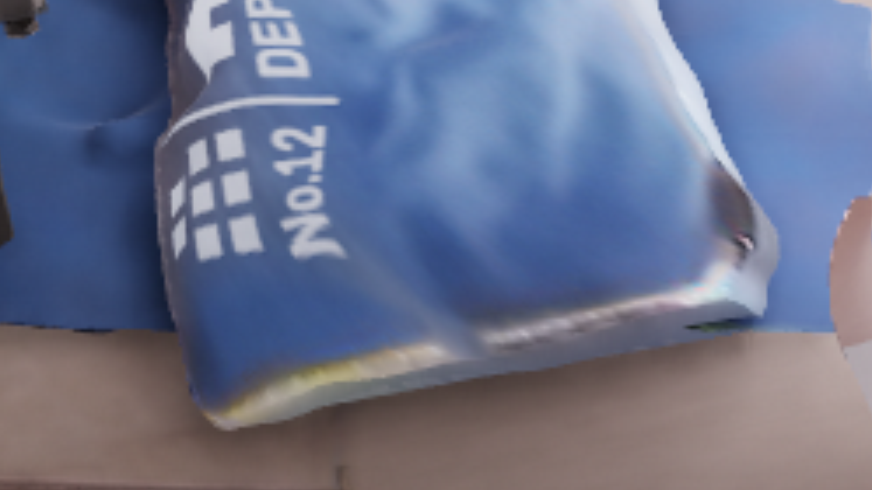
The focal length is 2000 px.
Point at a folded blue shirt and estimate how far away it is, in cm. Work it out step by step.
Position in the image: (432, 103)
Edges: (154, 173), (692, 70)
Span in the image = sqrt((692 - 154)**2 + (173 - 70)**2) = 548 px
True span ~ 29.4 cm
Depth = focal length * true span / span in the image = 2000 * 29.4 / 548 = 107.3 cm
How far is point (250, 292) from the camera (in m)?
0.994
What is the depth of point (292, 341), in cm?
98.0
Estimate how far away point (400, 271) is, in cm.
98.7
